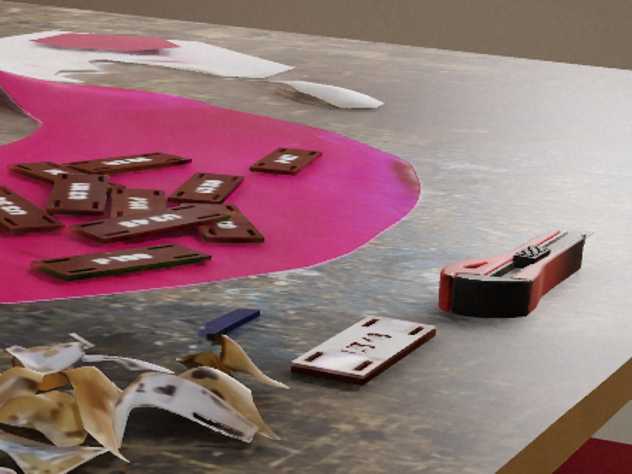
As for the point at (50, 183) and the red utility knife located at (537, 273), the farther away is the point at (50, 183).
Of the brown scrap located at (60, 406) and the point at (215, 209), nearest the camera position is the brown scrap located at (60, 406).
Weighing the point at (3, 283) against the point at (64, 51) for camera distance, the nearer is the point at (3, 283).
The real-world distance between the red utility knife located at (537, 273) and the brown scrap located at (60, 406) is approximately 27.9cm.
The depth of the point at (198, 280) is 74.0cm.
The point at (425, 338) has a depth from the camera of 66.3cm.
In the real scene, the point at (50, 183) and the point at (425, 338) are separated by 33.2cm, point to point.
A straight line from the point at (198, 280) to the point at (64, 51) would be 83.2cm long.
